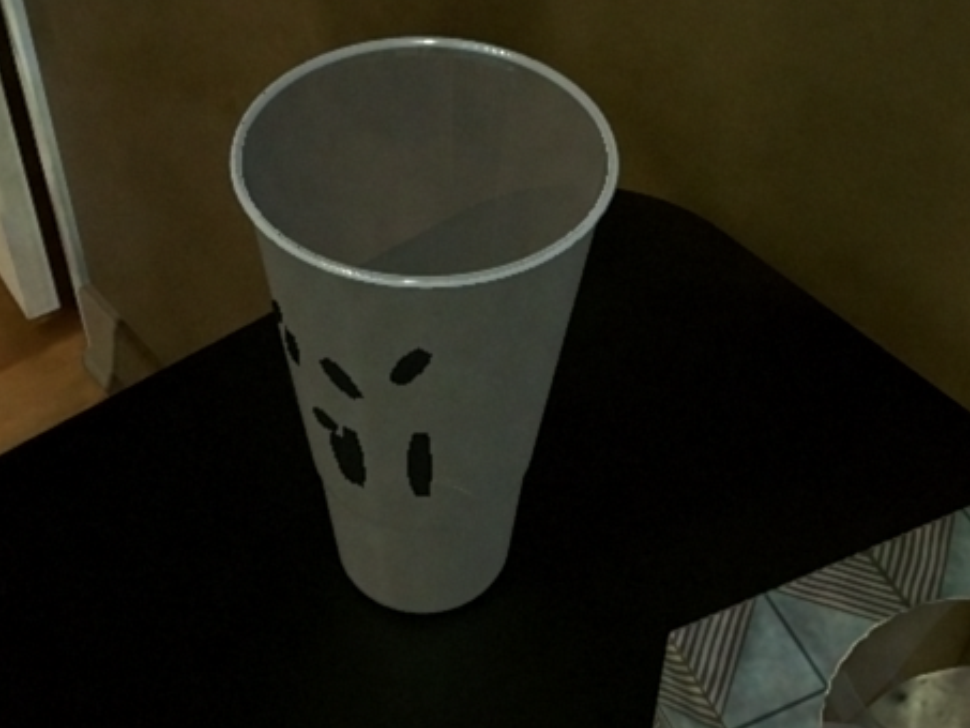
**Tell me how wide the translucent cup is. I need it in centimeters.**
8.2 centimetres.

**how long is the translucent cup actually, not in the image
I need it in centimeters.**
14.0 centimetres.

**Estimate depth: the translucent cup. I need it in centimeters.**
43.3 centimetres.

